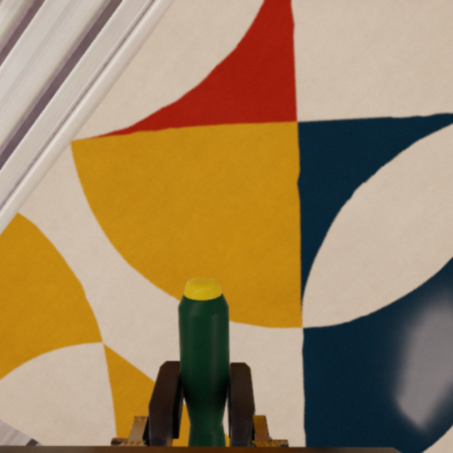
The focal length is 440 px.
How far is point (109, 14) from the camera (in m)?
0.310
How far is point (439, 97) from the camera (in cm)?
31.6
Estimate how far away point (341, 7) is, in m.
0.301
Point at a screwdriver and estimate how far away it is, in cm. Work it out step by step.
Location: (194, 322)
Endpoints: (180, 362), (229, 361)
Size in the image = √((229 - 180)² + (362 - 361)²) = 49 px
Physical size ≈ 2.1 cm
Depth = focal length × physical size / size in the image = 440 × 2.1 / 49 = 18.9 cm
